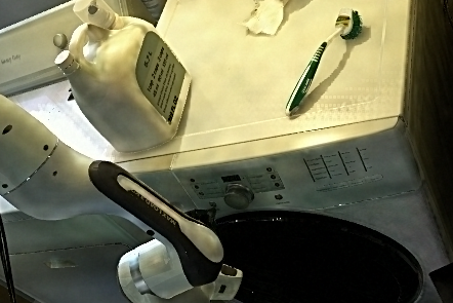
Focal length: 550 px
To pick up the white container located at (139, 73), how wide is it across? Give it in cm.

The physical width of the white container located at (139, 73) comes out to 23.9 cm.

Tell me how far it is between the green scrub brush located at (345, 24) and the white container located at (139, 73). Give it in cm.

The 3D distance between the green scrub brush located at (345, 24) and the white container located at (139, 73) comes to 41.2 cm.

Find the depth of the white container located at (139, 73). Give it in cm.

The estimated depth of the white container located at (139, 73) from the camera is 107.8 cm.

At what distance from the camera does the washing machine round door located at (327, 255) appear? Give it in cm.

As far as I can tell, the washing machine round door located at (327, 255) is 116.5 cm from the camera.

